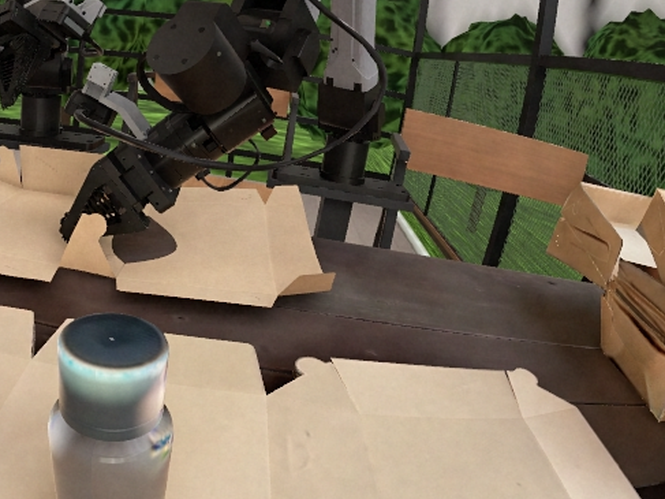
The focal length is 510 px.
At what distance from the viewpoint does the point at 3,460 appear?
16.7 centimetres

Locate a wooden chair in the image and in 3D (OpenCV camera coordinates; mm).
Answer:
(534, 168), at (469, -174, 1111)

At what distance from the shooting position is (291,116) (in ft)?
4.500

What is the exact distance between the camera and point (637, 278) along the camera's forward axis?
384 mm

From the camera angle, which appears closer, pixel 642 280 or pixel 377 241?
pixel 642 280

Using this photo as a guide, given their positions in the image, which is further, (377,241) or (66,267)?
(377,241)

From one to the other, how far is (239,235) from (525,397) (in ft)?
1.007

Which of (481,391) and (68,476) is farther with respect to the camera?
(481,391)

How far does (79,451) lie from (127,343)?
36mm

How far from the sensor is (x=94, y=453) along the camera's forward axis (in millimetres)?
126

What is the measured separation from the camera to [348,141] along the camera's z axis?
688 mm

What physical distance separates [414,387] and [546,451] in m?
0.089

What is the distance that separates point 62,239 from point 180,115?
0.152 meters

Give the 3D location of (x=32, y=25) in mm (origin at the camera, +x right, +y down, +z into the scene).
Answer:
(-309, -240, 437)

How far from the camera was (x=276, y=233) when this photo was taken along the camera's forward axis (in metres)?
0.512

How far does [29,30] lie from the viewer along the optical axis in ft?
1.420

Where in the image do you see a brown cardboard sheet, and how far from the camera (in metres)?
(209, 267), 0.421 metres

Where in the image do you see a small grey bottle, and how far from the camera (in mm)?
(115, 490), 131 mm

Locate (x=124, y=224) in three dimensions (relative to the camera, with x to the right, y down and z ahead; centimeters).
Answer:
(-16.5, -1.9, 38.5)

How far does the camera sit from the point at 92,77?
0.362 m
